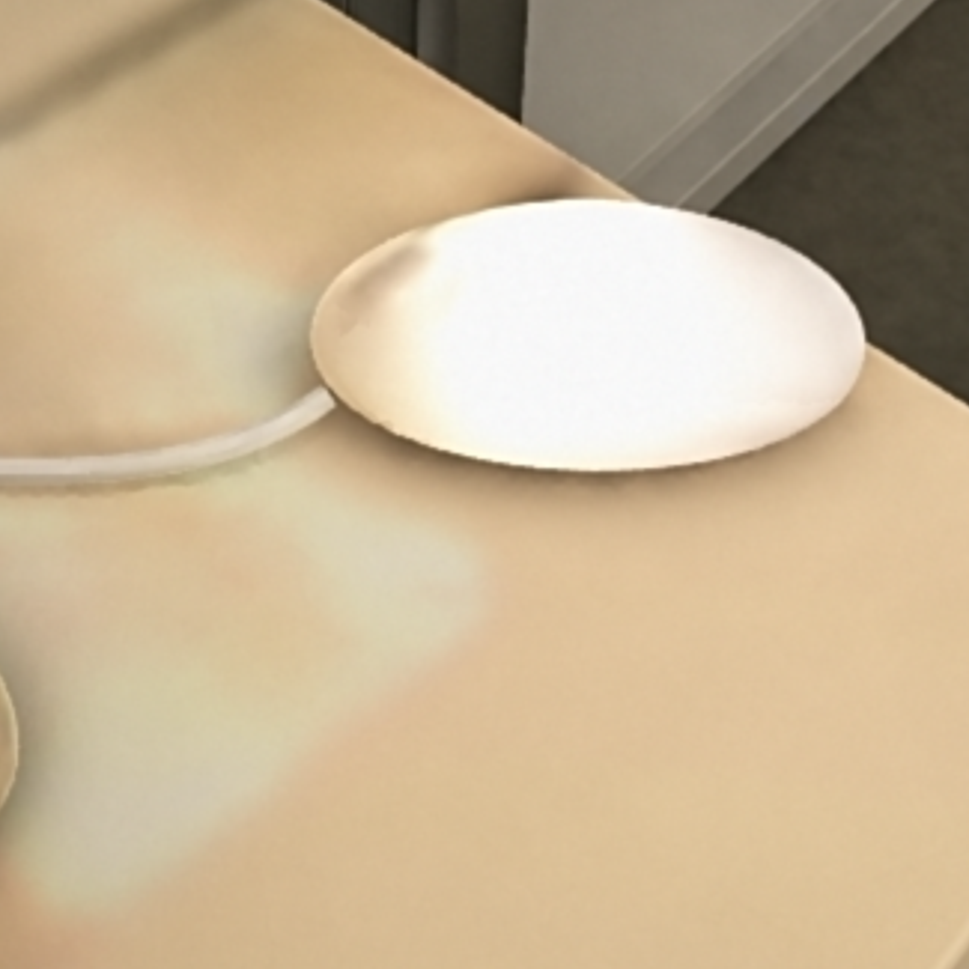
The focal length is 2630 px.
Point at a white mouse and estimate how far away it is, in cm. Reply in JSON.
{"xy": [433, 353], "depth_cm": 41.6}
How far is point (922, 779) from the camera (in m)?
0.389
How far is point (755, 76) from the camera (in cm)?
160.4
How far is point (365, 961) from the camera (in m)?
0.363
